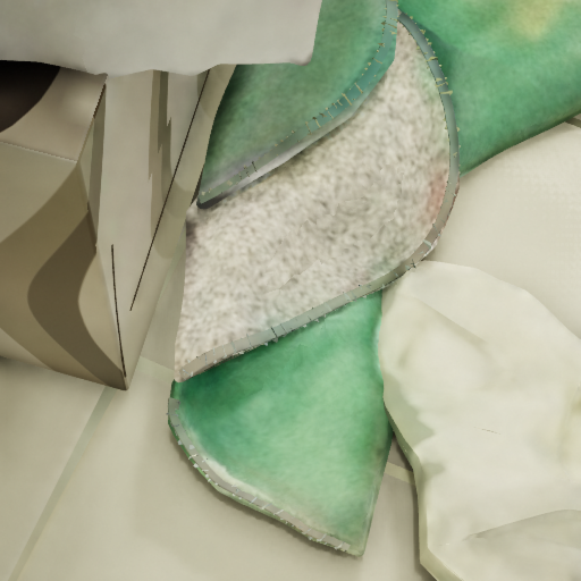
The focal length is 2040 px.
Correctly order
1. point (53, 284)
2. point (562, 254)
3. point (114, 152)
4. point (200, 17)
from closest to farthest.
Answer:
point (200, 17) < point (114, 152) < point (53, 284) < point (562, 254)

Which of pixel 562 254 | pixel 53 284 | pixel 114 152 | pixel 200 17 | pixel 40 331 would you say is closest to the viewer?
pixel 200 17

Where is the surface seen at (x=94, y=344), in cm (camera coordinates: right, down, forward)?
(-4.9, 1.4, 51.2)

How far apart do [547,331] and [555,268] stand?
22mm

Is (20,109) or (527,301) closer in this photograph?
(20,109)

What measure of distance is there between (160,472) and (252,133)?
91 mm

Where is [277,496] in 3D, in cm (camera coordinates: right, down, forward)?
(-0.3, 5.1, 50.5)

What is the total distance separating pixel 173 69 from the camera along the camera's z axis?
16.88 inches

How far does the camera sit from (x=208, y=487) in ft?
1.73

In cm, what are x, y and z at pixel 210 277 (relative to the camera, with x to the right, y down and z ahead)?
(-2.0, -0.3, 51.5)

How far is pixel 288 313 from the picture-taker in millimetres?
522

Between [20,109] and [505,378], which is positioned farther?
[505,378]

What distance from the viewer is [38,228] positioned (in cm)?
45.6

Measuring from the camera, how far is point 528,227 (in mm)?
553

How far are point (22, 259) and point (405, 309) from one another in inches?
4.49

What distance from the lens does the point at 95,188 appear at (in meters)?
0.44

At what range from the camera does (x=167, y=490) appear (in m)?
0.53

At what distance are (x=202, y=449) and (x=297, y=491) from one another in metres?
0.03

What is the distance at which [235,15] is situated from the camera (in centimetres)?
42.2

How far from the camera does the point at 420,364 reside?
53.4 centimetres

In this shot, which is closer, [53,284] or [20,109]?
[20,109]

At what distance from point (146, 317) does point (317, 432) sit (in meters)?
0.06

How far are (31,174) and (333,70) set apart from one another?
5.09 inches
